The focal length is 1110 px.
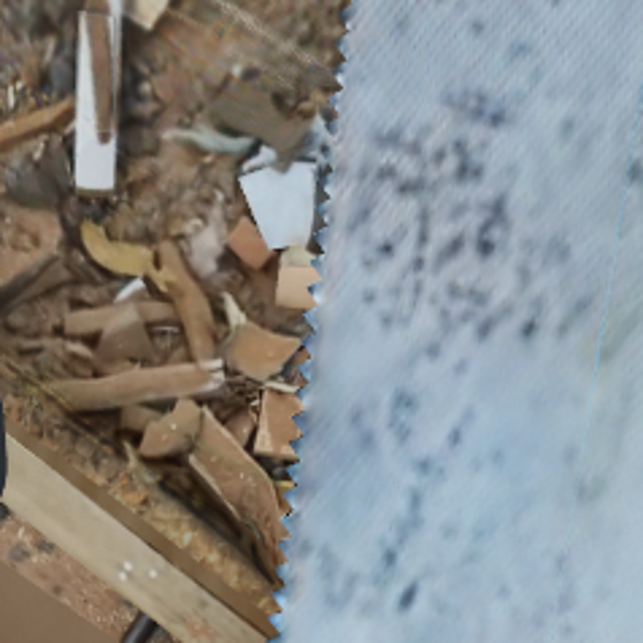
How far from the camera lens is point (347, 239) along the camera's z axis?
0.152 m

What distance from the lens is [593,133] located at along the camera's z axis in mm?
144

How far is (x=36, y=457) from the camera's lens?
1.037 metres

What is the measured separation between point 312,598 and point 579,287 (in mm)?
59

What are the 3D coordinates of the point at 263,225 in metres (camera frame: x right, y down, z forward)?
(-0.054, -0.092, 1.052)

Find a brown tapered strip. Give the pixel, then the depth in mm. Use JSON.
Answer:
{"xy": [93, 49], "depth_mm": 1051}

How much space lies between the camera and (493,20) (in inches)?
5.63

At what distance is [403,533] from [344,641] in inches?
0.74

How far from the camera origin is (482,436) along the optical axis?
155 millimetres

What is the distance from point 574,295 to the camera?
149 millimetres

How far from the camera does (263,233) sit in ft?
3.455

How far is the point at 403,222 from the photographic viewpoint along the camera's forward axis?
151mm

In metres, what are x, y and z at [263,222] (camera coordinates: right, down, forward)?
(-0.054, -0.094, 1.051)

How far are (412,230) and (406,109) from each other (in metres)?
0.017

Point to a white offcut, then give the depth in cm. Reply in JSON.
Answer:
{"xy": [271, 203], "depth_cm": 104.6}
